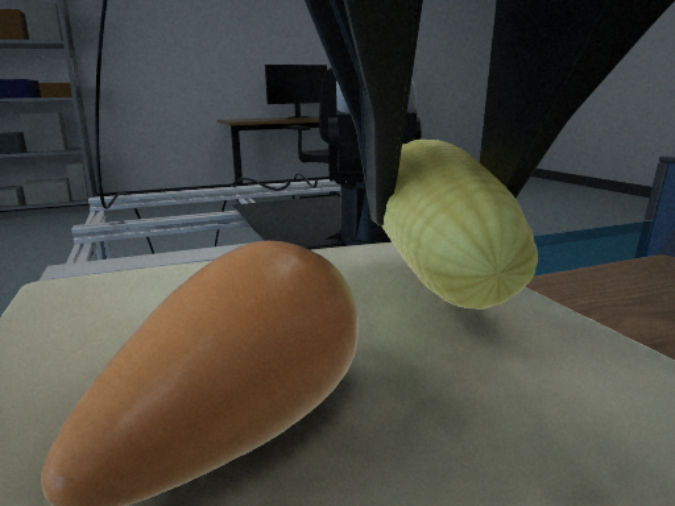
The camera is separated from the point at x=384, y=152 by 11.9 centimetres.
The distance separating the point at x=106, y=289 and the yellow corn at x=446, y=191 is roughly 10.9 centimetres.
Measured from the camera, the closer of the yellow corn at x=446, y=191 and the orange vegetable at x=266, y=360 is the orange vegetable.
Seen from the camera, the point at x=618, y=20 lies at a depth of 9.7 centimetres.
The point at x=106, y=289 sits 15.8 centimetres from the camera.
